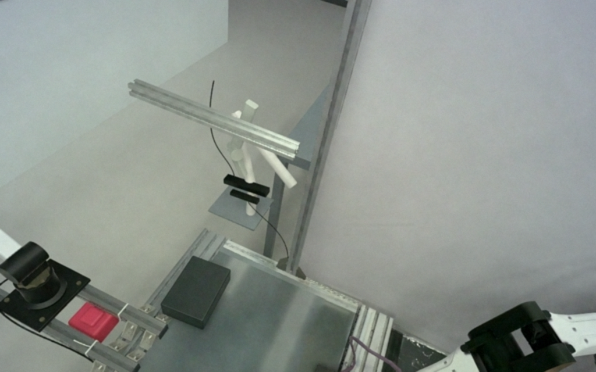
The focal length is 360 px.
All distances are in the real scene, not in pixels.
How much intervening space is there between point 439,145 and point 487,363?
0.358 meters

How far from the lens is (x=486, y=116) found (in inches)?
22.80

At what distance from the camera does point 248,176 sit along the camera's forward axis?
3.445 feet

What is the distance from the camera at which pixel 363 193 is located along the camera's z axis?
75.3 centimetres

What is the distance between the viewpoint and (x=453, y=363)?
590 mm

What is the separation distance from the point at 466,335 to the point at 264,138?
26.96 inches

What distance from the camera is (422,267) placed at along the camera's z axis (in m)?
0.823

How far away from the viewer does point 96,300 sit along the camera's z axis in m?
0.850

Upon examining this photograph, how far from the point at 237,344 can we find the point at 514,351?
1.872 ft

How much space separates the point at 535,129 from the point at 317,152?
1.187ft

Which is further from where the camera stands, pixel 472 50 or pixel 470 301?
pixel 470 301

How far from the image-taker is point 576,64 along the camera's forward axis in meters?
0.496

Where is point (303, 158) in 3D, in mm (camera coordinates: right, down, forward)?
(21, -102, 1364)

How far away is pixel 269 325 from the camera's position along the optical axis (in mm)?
892

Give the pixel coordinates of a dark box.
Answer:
(208, 276)

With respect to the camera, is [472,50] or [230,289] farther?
[230,289]

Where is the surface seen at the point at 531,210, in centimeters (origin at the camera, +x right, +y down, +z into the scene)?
(42.1, 4.5, 65.2)
